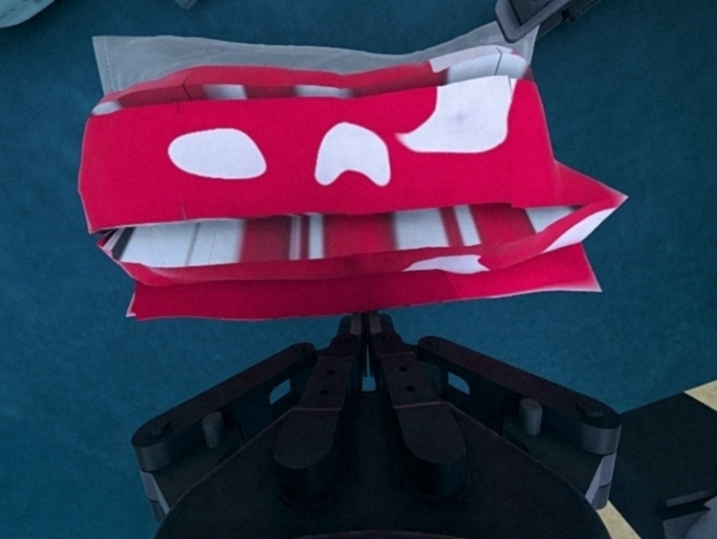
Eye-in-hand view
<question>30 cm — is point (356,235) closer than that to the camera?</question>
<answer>yes</answer>
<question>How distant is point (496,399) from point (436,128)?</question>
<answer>approx 9.6 cm</answer>
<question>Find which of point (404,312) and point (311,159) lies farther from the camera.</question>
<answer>That would be point (404,312).</answer>
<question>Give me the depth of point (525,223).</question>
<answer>Around 11.9 cm.</answer>
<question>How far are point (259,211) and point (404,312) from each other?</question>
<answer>Looks like 17.1 cm.</answer>
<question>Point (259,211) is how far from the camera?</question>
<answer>I'd estimate 10.5 cm.</answer>
